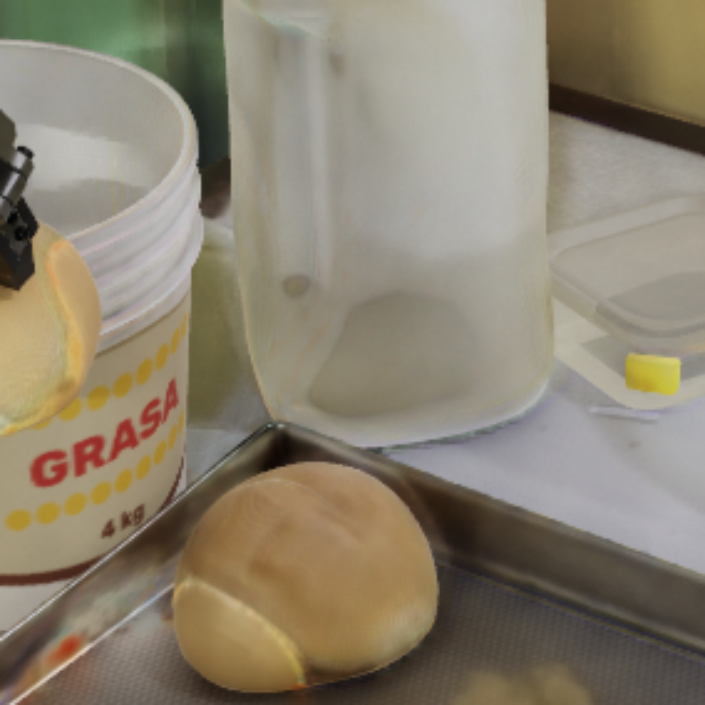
Is the golden roll at 336,574 more than 3in in width?
=> yep
